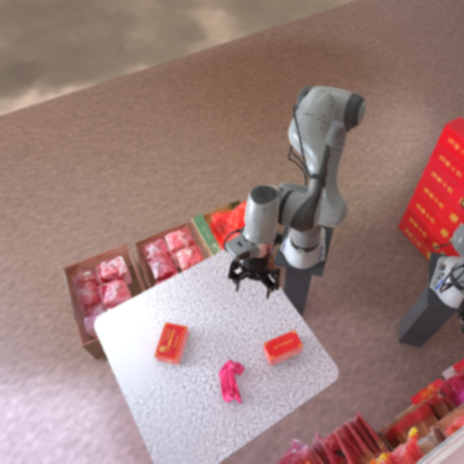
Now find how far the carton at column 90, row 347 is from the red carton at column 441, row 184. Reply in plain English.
The red carton at column 441, row 184 and the carton at column 90, row 347 sit about 1.82 m from each other.
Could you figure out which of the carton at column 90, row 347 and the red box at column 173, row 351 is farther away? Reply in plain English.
Of the pair the carton at column 90, row 347 and the red box at column 173, row 351, the one farther out is the carton.
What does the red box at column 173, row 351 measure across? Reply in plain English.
In reality, the red box at column 173, row 351 is 0.09 m wide.
